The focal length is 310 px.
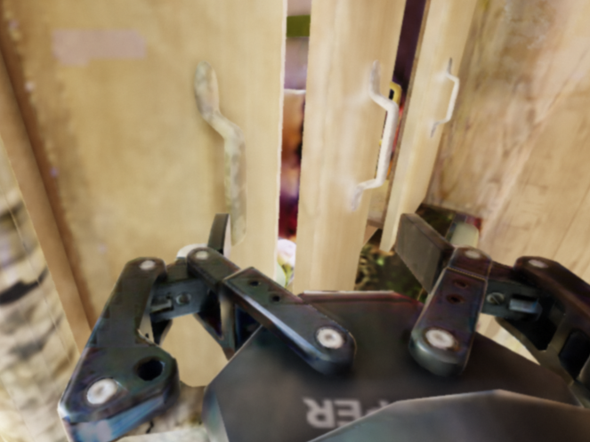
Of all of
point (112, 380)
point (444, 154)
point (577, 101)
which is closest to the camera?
point (112, 380)

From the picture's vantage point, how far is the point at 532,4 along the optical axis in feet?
2.197

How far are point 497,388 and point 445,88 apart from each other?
2.014 ft

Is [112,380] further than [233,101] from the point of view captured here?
No

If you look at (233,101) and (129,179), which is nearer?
(129,179)

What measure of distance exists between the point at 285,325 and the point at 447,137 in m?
0.871

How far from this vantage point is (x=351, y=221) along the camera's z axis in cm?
31.7

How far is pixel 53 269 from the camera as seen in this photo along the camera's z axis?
131mm

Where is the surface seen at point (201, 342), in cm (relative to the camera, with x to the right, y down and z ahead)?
(-6.8, 8.6, 21.7)

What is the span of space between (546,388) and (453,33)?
558 millimetres

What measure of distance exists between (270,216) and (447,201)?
0.763m

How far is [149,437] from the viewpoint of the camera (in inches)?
2.50

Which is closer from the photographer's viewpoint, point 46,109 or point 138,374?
point 138,374

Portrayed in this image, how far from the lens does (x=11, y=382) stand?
3.42 inches

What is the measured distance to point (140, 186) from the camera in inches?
5.40

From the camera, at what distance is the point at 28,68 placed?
9.0 centimetres

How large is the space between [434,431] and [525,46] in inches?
34.70

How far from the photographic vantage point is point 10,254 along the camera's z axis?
77 millimetres

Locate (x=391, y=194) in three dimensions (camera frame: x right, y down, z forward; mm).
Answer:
(150, -44, 533)

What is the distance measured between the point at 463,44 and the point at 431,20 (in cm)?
24.8

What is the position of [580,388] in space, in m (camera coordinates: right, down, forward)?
(0.067, 0.040, 0.086)

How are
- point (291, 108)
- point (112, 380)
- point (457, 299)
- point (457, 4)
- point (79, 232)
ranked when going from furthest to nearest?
1. point (457, 4)
2. point (291, 108)
3. point (79, 232)
4. point (457, 299)
5. point (112, 380)

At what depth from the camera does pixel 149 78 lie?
12.6cm
